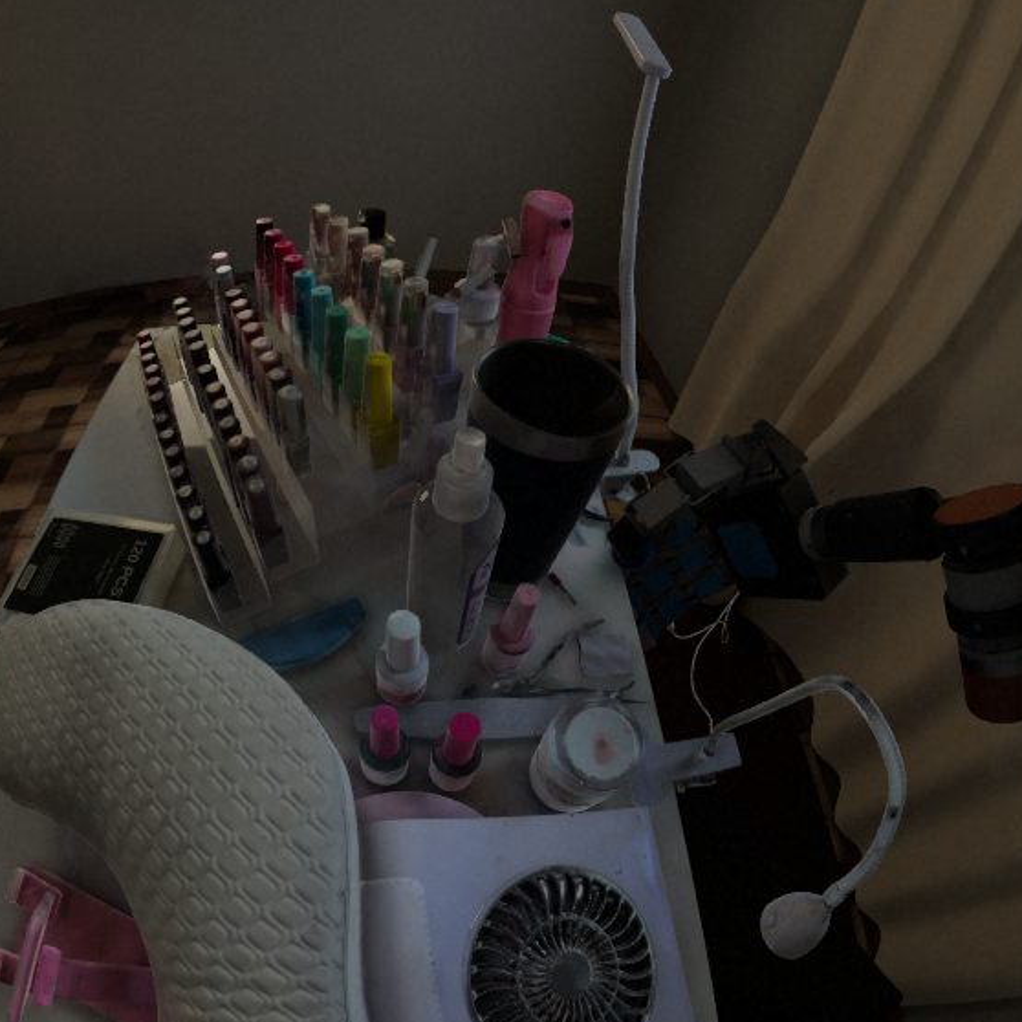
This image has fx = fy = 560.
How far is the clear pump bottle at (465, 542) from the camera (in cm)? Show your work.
Real size ≈ 4.6 cm
Opposite edges: (410, 528), (495, 550)
Apparent size = √((495 - 410)² + (550 - 528)²) = 88 px
Distance from the camera = focal length · real size / apparent size = 560 · 4.6 / 88 = 29.3 cm
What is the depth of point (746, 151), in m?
1.29
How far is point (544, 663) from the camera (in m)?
0.38
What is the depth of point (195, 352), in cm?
36.2
